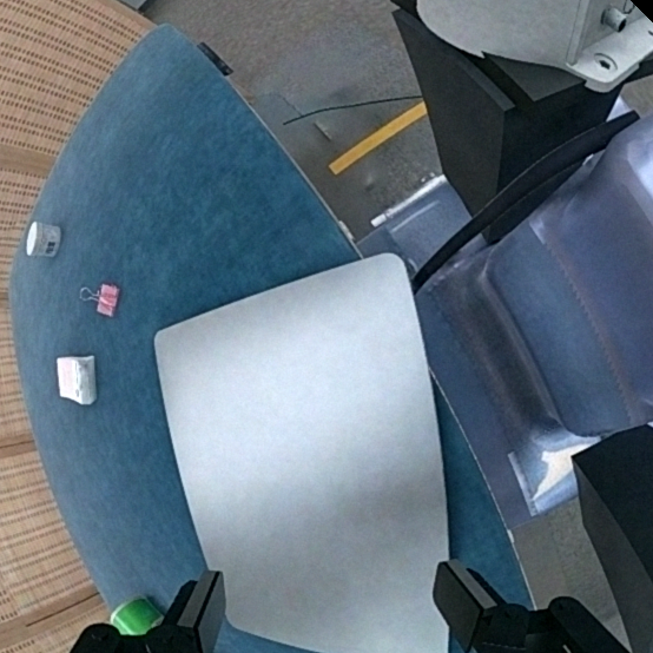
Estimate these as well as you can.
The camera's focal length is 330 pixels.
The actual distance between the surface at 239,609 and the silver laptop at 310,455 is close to 194 mm.
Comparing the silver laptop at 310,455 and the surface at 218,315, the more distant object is the surface at 218,315.
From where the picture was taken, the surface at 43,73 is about 471 mm away.
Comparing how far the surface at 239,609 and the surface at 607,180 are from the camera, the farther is the surface at 239,609.
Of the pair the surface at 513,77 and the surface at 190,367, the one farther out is the surface at 190,367.
